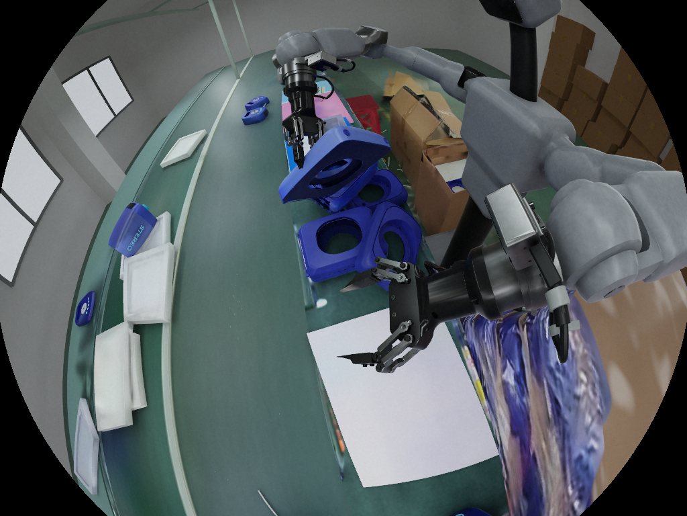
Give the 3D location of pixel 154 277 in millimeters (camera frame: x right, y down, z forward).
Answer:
(-741, 78, 740)

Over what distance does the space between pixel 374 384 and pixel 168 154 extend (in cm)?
186.4

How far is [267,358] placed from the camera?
0.61 m

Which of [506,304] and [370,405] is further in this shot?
[370,405]

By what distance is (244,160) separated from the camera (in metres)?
1.10

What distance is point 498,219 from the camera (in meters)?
0.12

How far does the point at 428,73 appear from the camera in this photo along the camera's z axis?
54.6 centimetres

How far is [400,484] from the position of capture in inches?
15.09

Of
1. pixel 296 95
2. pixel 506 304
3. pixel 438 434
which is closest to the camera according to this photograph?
pixel 506 304

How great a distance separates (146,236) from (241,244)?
1.879 feet

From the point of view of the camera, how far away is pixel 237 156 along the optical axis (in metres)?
1.14

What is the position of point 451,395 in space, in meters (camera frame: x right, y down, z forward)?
(0.263, 0.333, 0.479)

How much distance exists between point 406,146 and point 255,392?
177.5 centimetres

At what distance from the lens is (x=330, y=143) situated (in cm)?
38.3

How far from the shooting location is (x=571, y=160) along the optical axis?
0.28 metres

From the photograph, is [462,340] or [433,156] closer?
[462,340]

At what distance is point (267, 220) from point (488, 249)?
807 millimetres
